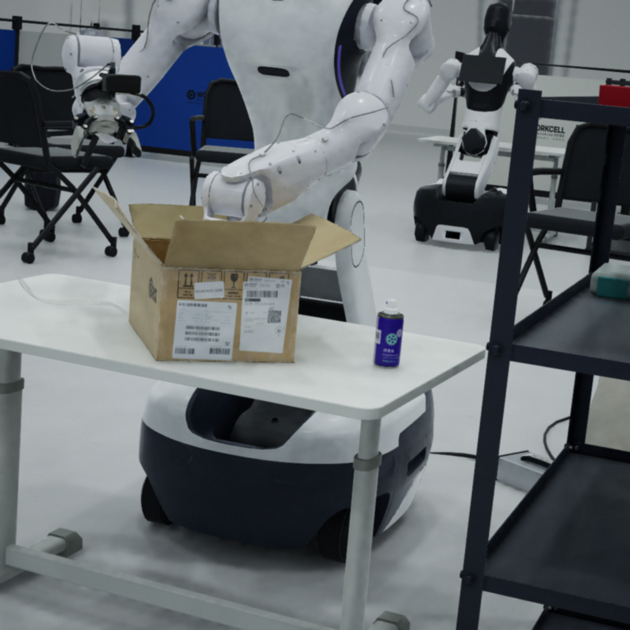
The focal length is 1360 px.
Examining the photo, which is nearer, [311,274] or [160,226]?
[160,226]

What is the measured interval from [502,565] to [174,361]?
626 millimetres

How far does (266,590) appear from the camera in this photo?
2835mm

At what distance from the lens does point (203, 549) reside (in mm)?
3031

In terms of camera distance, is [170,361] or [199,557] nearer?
[170,361]

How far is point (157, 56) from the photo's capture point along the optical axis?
290.7 cm

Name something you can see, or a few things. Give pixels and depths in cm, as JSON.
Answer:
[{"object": "clear strip", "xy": [23, 285], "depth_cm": 267.0}, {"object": "rack", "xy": [558, 538], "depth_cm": 222.0}, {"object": "blue spray can", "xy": [384, 357], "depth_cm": 231.1}, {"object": "brown cardboard box", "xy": [184, 292], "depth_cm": 222.0}]

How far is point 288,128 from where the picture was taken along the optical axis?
2.898 meters

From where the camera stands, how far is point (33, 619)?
2.604m

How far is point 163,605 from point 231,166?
2.777ft

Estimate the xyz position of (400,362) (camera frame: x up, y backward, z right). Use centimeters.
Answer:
(-8.2, -237.8, 14.9)

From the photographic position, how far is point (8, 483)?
2.703 meters

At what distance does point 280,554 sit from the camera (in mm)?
3040

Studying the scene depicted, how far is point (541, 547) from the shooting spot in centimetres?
217.4

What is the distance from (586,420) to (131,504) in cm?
116.8

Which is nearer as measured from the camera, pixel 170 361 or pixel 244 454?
pixel 170 361

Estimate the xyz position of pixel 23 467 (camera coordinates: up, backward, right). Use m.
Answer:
(-0.392, -3.492, -0.749)

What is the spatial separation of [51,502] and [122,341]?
102.2cm
